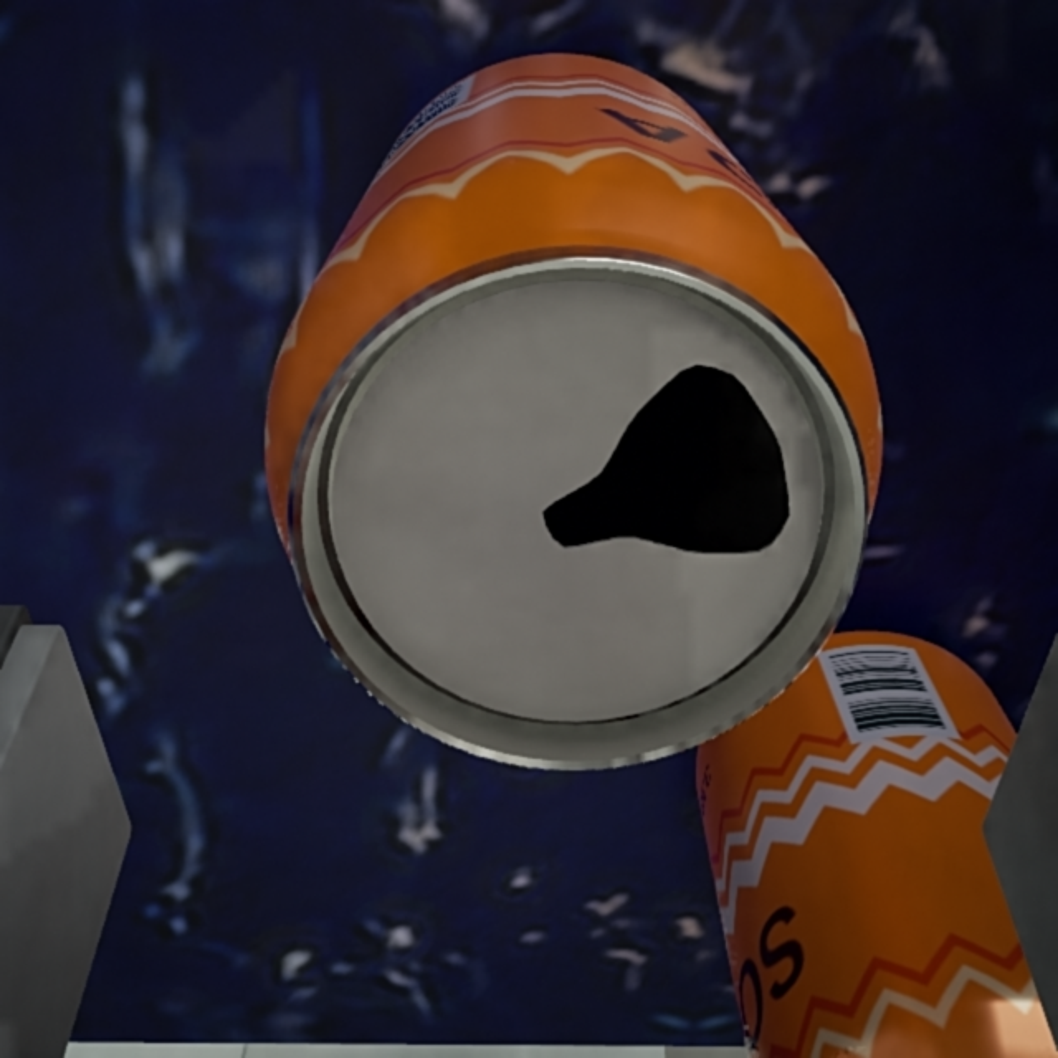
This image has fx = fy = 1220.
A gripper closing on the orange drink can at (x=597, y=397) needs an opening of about 6 cm.
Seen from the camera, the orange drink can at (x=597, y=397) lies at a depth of 11 cm.
